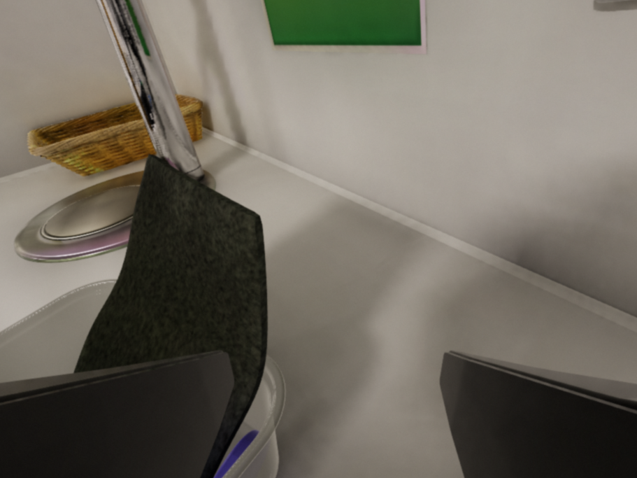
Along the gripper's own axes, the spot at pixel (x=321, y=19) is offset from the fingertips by 23 mm left, 79 mm up and 290 mm forward.
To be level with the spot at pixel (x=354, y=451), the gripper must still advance 36 mm.
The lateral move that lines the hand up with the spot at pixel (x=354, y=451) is 5 mm right.
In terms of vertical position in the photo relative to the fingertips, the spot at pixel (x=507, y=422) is further down.
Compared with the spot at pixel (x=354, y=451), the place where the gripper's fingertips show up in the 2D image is higher.
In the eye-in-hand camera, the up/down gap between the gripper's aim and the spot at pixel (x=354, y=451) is 99 mm down.
